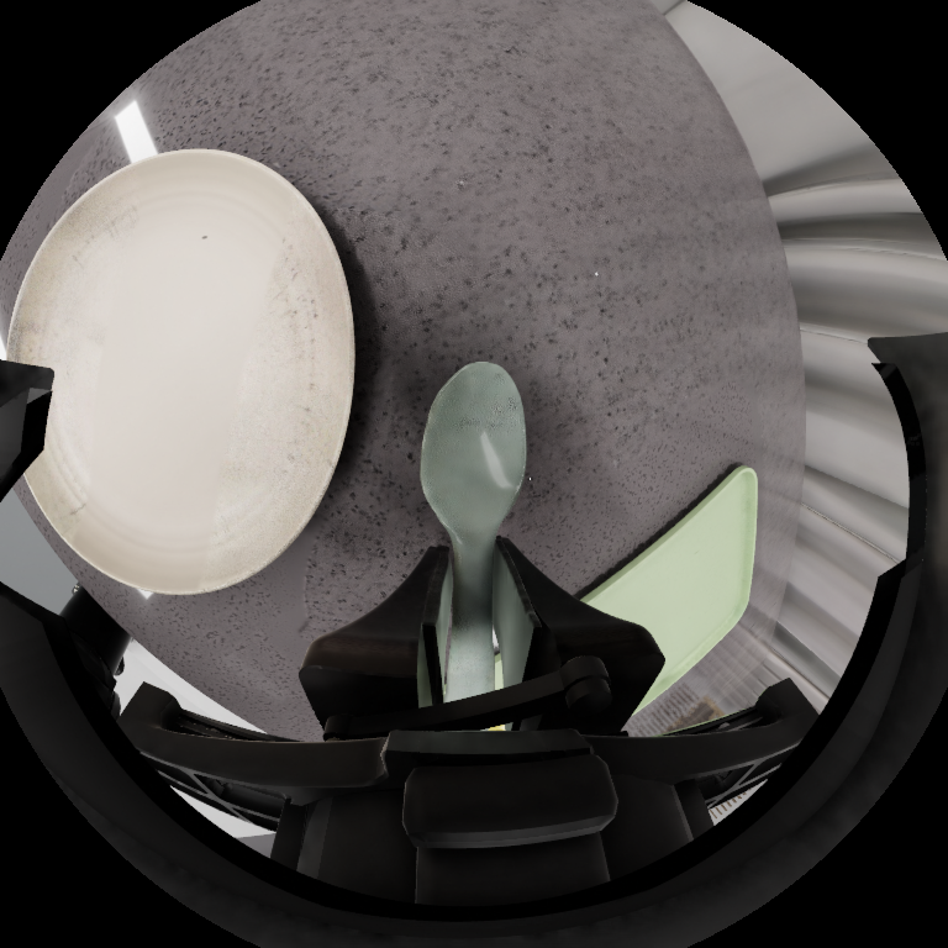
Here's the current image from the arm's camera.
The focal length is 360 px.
Counting only the direction the gripper points, the cream plate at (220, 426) is ahead of the jaw tips by 0.028 m.
The lateral shift required before the jaws line up with the cream plate is 0.111 m left.
